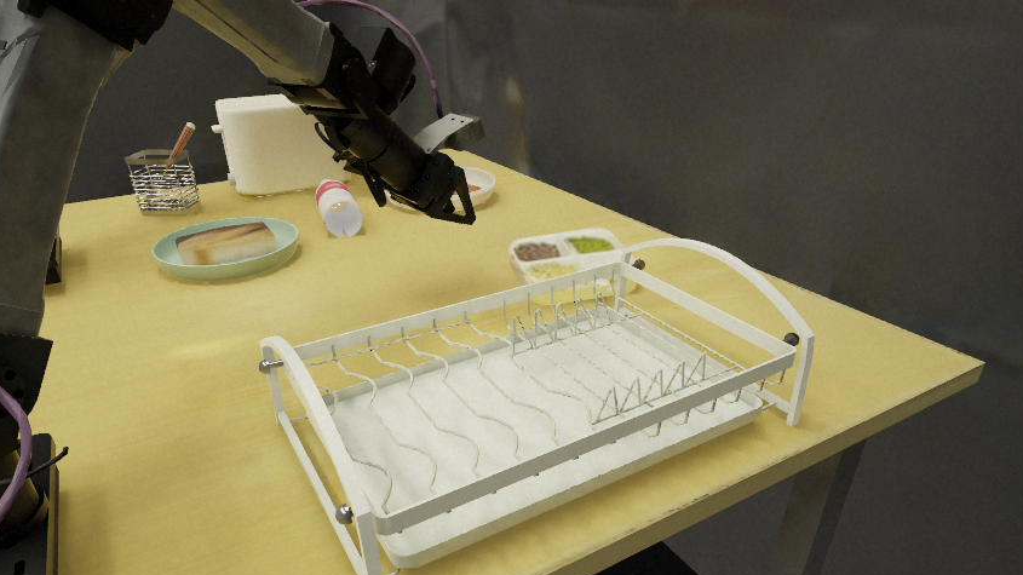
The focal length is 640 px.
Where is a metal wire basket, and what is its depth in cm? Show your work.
Location: (156, 208)
Endpoints: (154, 148), (172, 216)
Span in pixels = √((172 − 154)² + (216 − 148)²) = 70 px
Physical span ≈ 13.0 cm
Distance from the camera = focal length × physical span / span in pixels = 640 × 13.0 / 70 = 118.9 cm
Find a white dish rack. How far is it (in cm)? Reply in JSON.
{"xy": [749, 333], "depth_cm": 59.5}
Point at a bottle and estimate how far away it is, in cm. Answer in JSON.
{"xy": [344, 208], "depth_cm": 100.4}
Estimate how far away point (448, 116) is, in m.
0.777
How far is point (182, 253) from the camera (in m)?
0.906
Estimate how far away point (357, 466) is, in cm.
52.5
